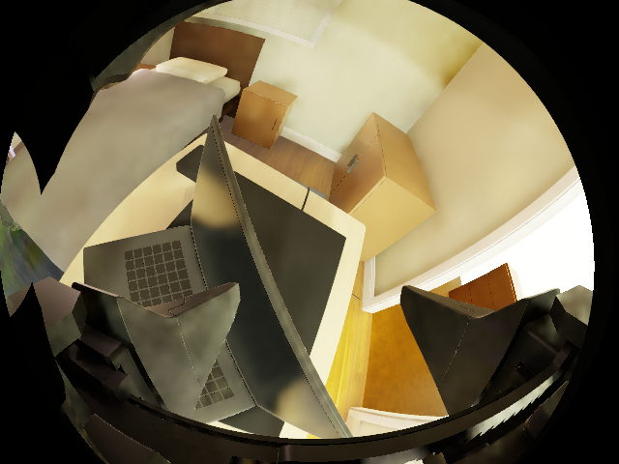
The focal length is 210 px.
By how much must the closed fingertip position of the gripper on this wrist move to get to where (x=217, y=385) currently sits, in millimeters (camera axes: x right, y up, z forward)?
(-147, -200, 140)

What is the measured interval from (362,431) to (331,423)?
4.525ft

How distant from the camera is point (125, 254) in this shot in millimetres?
273

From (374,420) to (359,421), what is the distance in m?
0.15

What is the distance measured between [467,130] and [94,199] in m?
2.23

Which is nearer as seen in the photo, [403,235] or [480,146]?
[480,146]

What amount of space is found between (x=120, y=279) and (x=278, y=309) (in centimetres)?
31.6

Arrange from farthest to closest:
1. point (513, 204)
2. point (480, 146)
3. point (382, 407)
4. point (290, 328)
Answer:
point (382, 407)
point (480, 146)
point (513, 204)
point (290, 328)

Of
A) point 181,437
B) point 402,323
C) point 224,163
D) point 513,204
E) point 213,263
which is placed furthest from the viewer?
point 402,323

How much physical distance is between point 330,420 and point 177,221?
404mm

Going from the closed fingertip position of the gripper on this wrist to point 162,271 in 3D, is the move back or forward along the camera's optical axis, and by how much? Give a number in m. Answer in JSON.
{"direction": "forward", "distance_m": 0.189}

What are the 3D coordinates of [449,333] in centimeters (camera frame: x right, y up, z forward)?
(5.3, -3.9, 6.3)

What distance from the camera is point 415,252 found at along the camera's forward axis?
4.249ft

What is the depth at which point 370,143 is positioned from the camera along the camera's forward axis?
1.50m

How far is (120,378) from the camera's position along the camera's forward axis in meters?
0.03

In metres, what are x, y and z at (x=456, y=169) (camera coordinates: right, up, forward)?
(0.975, 0.415, 1.158)

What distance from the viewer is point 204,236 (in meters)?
0.27

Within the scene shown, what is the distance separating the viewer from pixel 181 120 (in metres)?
1.08

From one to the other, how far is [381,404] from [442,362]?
1.75m

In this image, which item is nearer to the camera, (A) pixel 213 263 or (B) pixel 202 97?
(A) pixel 213 263

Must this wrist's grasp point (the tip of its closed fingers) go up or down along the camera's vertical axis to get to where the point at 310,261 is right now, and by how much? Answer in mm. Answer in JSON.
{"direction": "down", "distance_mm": 30}

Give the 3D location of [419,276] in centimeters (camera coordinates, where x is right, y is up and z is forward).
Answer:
(66.1, -27.1, 115.9)

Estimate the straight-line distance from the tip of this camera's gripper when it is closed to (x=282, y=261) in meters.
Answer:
0.33

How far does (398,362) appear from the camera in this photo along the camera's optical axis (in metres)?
1.44

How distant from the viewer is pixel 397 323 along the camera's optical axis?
164.6 centimetres

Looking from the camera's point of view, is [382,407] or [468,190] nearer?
[468,190]

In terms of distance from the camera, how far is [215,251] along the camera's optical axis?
0.760 feet
